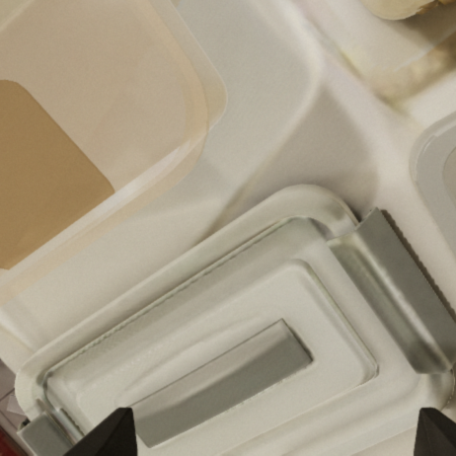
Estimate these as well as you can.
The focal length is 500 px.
In this picture, the point at column 155, row 407 is left of the gripper or right?
A) right
B) left
B

how far the point at column 239, row 442 from gripper fingers
A) 0.096 metres
B) 0.220 metres
C) 0.146 metres
B

What's the left-right separation from the fingertips to the point at column 223, row 366?
A) 0.022 metres right
B) 0.022 metres left
B

What advance is still needed to bring the fingertips level with the point at column 155, row 407?
A) 0.043 metres
B) 0.156 metres
C) 0.296 metres
D) 0.082 metres
B

